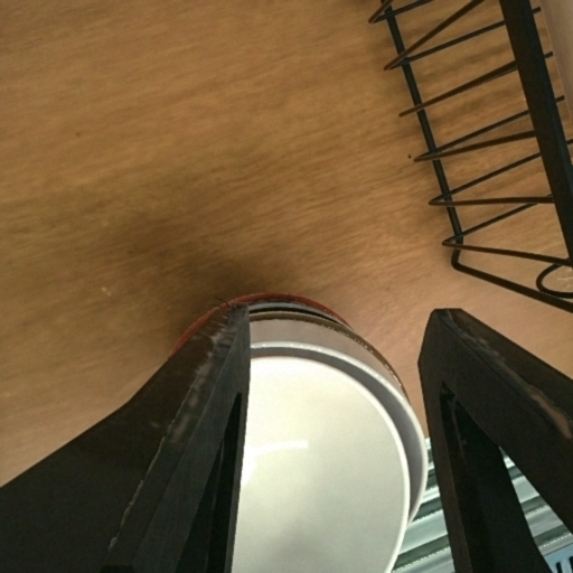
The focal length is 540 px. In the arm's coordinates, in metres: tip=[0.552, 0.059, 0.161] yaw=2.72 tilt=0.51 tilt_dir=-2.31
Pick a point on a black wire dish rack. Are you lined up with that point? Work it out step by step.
Black wire dish rack: pixel (514, 16)
Where the gripper would land: (232, 244)
Gap right in the image: about 0.082 m
Gap up in the image: about 0.085 m
Image right, in the arm's axes = (cos(yaw), sin(yaw)) = (cos(2.72), sin(2.72)) = (-0.912, 0.409)
Image up, in the arm's axes = (-sin(yaw), cos(yaw)) = (-0.409, -0.912)
Move = gap right * image right + gap up * image up = 0.082 * (-0.912, 0.409) + 0.085 * (-0.409, -0.912) = (-0.110, -0.044) m
Goal = tip + move = (0.552, 0.059) + (-0.110, -0.044) = (0.442, 0.015) m
Distance to move = sqrt((-0.110)^2 + (-0.044)^2) = 0.118 m
Lined up (within 0.02 m)? 0.118 >= 0.02, so no
